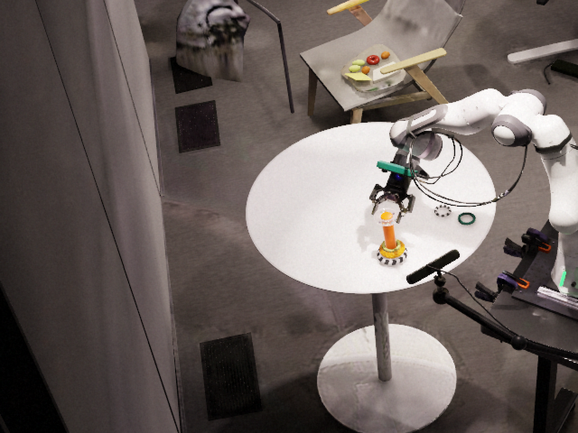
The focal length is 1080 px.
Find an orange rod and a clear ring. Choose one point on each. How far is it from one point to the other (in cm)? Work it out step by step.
Orange rod: at (390, 236), depth ≈ 364.1 cm
Clear ring: at (379, 220), depth ≈ 358.0 cm
Gap in the image plane ≈ 6.9 cm
Depth gap = 364.1 - 358.0 = 6.1 cm
Total distance = sqrt(gap in the image plane^2 + depth gap^2) = sqrt(6.9^2 + 6.1^2) = 9.2 cm
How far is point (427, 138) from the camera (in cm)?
349.2
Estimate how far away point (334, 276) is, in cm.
369.2
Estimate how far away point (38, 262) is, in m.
2.45
